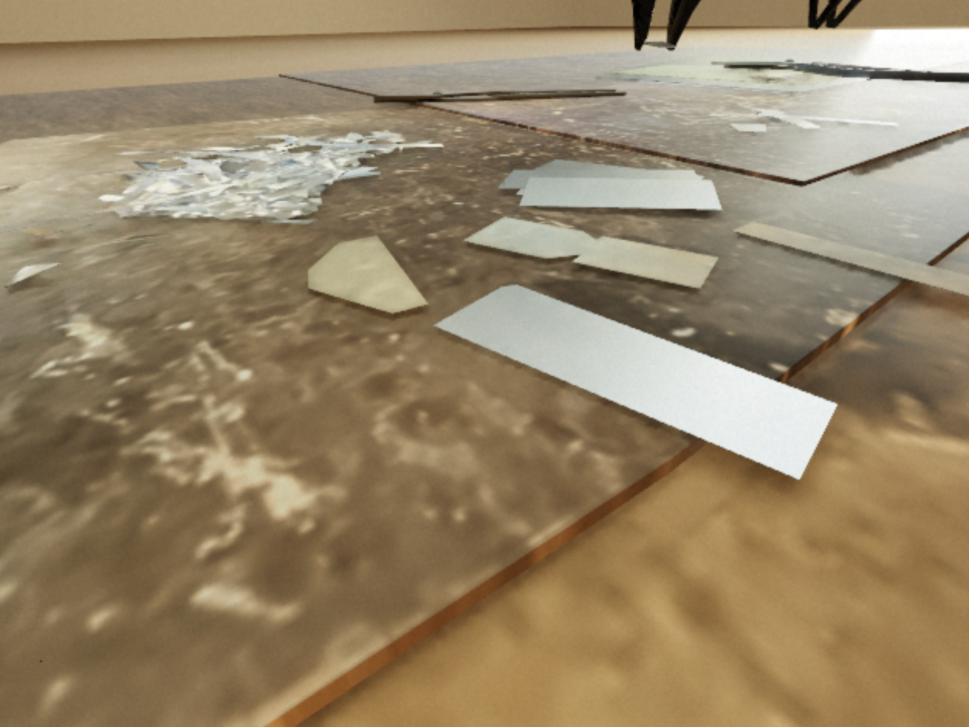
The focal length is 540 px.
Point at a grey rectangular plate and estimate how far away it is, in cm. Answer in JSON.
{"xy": [636, 362], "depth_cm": 18.7}
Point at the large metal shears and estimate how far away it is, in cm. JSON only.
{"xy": [898, 73], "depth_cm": 89.5}
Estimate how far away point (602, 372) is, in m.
0.183
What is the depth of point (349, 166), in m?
0.445
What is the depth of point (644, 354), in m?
0.191
